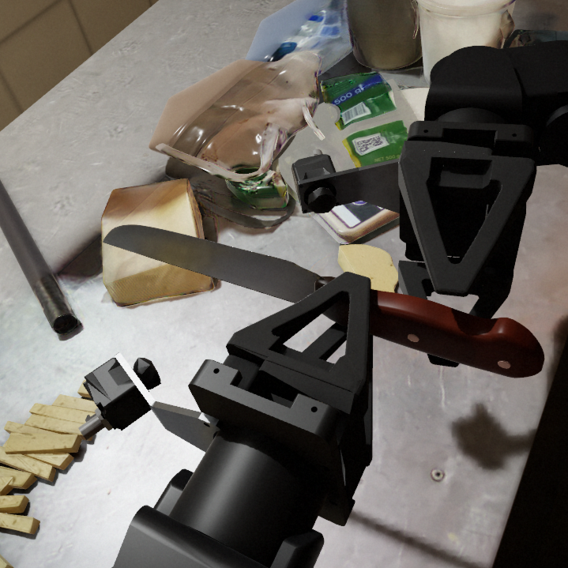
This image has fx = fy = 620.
lens-to-light blue packet at (x=309, y=17) distance	81.6 cm
camera range to the brownish plastic bag at (x=264, y=104)	71.0 cm
farther from camera (the dark gray tube at (x=47, y=297) vs the pale yellow stick at (x=47, y=443))	the dark gray tube
deeper of the spot at (x=8, y=441) and the spot at (x=444, y=280)	the spot at (x=8, y=441)
the knife at (x=484, y=345) compared to the spot at (x=369, y=44), nearer	the knife at (x=484, y=345)
the spot at (x=53, y=459) distance from lens	52.3 cm
the spot at (x=8, y=521) camera distance	49.5 cm
